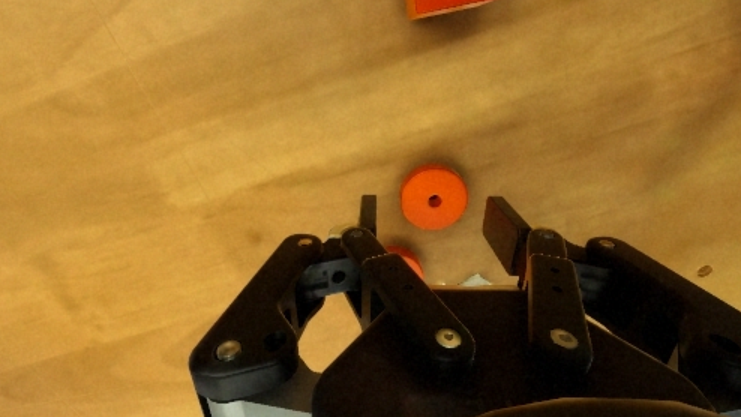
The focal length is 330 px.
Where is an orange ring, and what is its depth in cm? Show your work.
Location: (456, 204)
Opposite edges: (399, 196), (468, 196)
Size in pixels = 468 - 399 = 69 px
Actual size ≈ 3.7 cm
Distance from the camera = focal length * actual size / size in pixels = 330 * 3.7 / 69 = 17.7 cm
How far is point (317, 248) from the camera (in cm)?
11.4
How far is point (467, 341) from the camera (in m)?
0.07
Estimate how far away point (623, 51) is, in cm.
16.0
